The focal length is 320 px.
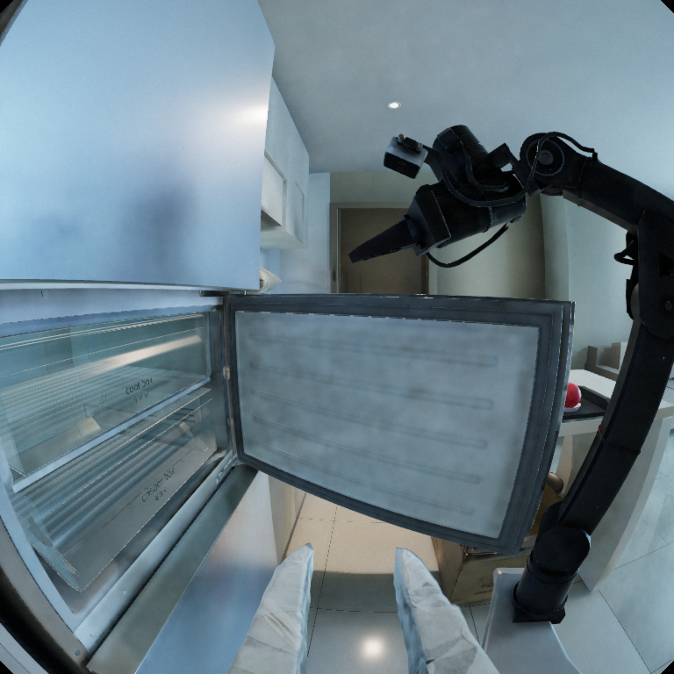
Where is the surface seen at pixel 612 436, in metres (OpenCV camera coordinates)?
(0.285, 0.103, 0.236)

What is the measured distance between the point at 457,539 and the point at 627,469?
10.28 inches

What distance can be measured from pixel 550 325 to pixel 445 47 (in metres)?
1.680

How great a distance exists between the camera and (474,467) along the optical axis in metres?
0.364

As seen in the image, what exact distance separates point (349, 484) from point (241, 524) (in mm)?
241

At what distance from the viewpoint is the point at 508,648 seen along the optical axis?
0.765 feet

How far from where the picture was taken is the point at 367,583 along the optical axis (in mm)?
1074

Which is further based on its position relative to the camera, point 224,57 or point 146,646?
point 224,57

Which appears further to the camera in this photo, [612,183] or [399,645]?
[399,645]

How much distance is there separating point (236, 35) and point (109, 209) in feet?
1.507

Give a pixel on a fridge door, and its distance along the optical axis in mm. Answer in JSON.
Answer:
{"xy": [366, 403], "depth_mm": 445}

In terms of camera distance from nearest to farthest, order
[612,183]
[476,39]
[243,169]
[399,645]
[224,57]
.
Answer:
[612,183] → [224,57] → [243,169] → [399,645] → [476,39]

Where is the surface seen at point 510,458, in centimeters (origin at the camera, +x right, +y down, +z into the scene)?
(21.3, 15.0, 33.8)

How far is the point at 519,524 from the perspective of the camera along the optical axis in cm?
33.4

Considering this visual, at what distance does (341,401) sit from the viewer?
469 mm

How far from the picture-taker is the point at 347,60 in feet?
4.187

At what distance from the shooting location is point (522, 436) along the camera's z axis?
331mm

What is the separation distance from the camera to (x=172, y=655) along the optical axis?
0.222 meters
